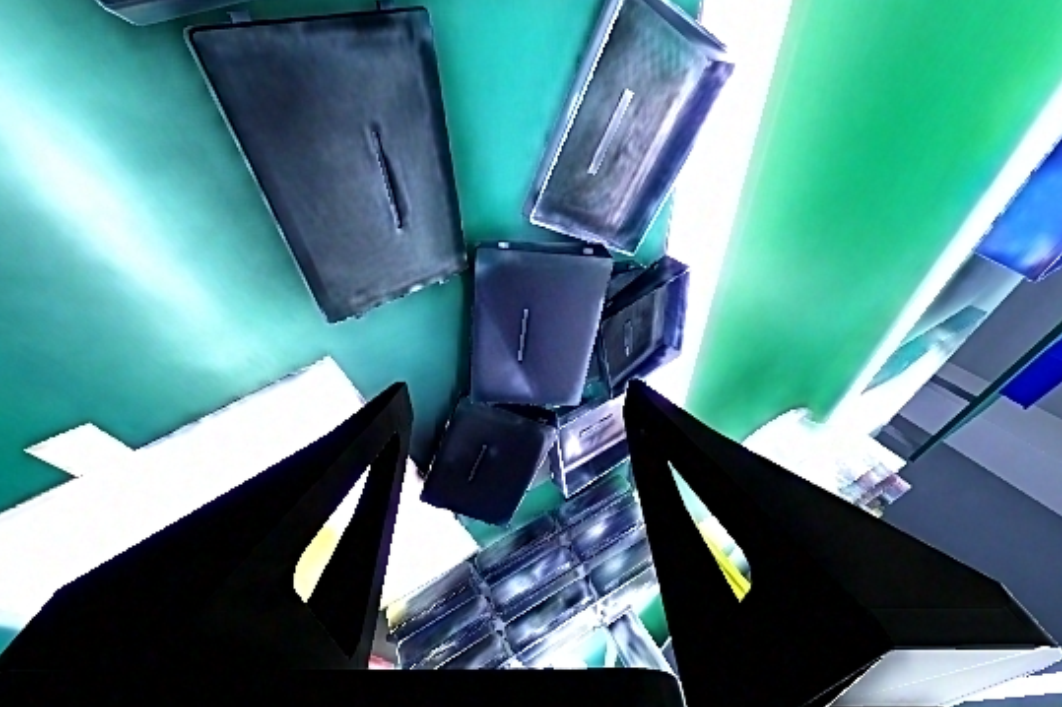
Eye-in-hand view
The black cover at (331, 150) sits 105 millimeters from the camera.
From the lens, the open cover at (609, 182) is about 166 millimeters away.
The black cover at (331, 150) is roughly 56 millimeters across.
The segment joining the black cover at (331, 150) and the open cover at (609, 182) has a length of 110 millimeters.
